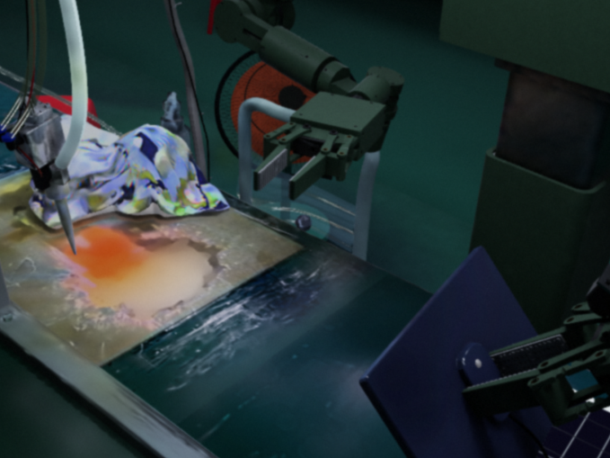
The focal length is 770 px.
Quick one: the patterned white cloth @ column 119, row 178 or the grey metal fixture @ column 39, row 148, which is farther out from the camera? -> The patterned white cloth lies farther out.
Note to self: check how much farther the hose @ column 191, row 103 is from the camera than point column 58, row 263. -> About 47.8 centimetres further away.
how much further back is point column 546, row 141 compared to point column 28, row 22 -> Just about 17.1 centimetres.
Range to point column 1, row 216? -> Approximately 105.2 centimetres.
